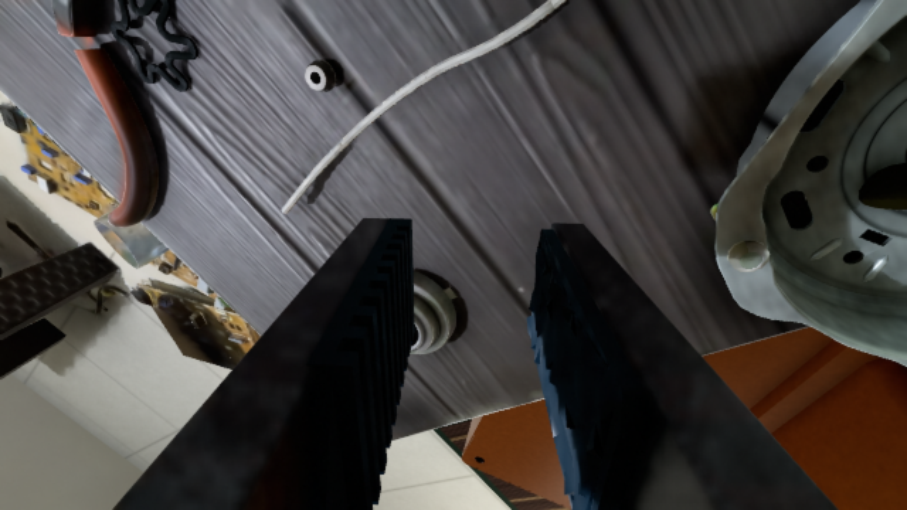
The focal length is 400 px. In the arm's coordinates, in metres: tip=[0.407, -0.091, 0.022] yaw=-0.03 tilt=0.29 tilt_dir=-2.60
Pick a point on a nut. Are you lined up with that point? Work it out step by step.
Nut: at (315, 85)
Spot straight below the gripper: (516, 173)
Offset right in the image ≈ -0.064 m
Offset up in the image ≈ 0.022 m
Image right, in the arm's axes = (cos(yaw), sin(yaw)) = (cos(-0.03), sin(-0.03)) = (1.000, -0.030)
Image up, in the arm's axes = (-sin(yaw), cos(yaw)) = (0.030, 1.000)
Move = offset right * image right + offset up * image up = -0.064 * (1.000, -0.030) + 0.022 * (0.030, 1.000) = (-0.063, 0.024) m
Goal = tip + move = (0.407, -0.091) + (-0.063, 0.024) = (0.344, -0.067) m
Distance to move = sqrt((-0.063)^2 + 0.024^2) = 0.067 m
Lined up (within 0.02 m)? 0.067 >= 0.02, so no
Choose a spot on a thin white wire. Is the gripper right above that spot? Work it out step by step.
Thin white wire: at (438, 71)
Spot straight below the gripper: (516, 173)
Offset right in the image ≈ -0.024 m
Offset up in the image ≈ 0.027 m
Image right, in the arm's axes = (cos(yaw), sin(yaw)) = (cos(-0.03), sin(-0.03)) = (1.000, -0.030)
Image up, in the arm's axes = (-sin(yaw), cos(yaw)) = (0.030, 1.000)
Move = offset right * image right + offset up * image up = -0.024 * (1.000, -0.030) + 0.027 * (0.030, 1.000) = (-0.023, 0.028) m
Goal = tip + move = (0.407, -0.091) + (-0.023, 0.028) = (0.384, -0.063) m
Distance to move = sqrt((-0.023)^2 + 0.028^2) = 0.036 m
Lined up (within 0.02 m)? 0.036 >= 0.02, so no
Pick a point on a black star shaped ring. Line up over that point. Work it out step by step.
Black star shaped ring: at (142, 12)
Spot straight below the gripper: (516, 173)
Offset right in the image ≈ -0.122 m
Offset up in the image ≈ 0.040 m
Image right, in the arm's axes = (cos(yaw), sin(yaw)) = (cos(-0.03), sin(-0.03)) = (1.000, -0.030)
Image up, in the arm's axes = (-sin(yaw), cos(yaw)) = (0.030, 1.000)
Move = offset right * image right + offset up * image up = -0.122 * (1.000, -0.030) + 0.040 * (0.030, 1.000) = (-0.121, 0.044) m
Goal = tip + move = (0.407, -0.091) + (-0.121, 0.044) = (0.286, -0.047) m
Distance to move = sqrt((-0.121)^2 + 0.044^2) = 0.129 m
Already lined up (within 0.02 m)? 0.129 >= 0.02, so no
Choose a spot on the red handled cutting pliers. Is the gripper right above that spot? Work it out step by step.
Red handled cutting pliers: at (133, 201)
Spot straight below the gripper: (516, 173)
Offset right in the image ≈ -0.157 m
Offset up in the image ≈ -0.029 m
Image right, in the arm's axes = (cos(yaw), sin(yaw)) = (cos(-0.03), sin(-0.03)) = (1.000, -0.030)
Image up, in the arm's axes = (-sin(yaw), cos(yaw)) = (0.030, 1.000)
Move = offset right * image right + offset up * image up = -0.157 * (1.000, -0.030) + (-0.029) * (0.030, 1.000) = (-0.158, -0.024) m
Goal = tip + move = (0.407, -0.091) + (-0.158, -0.024) = (0.249, -0.115) m
Distance to move = sqrt((-0.158)^2 + (-0.024)^2) = 0.160 m
Lined up (within 0.02 m)? 0.160 >= 0.02, so no
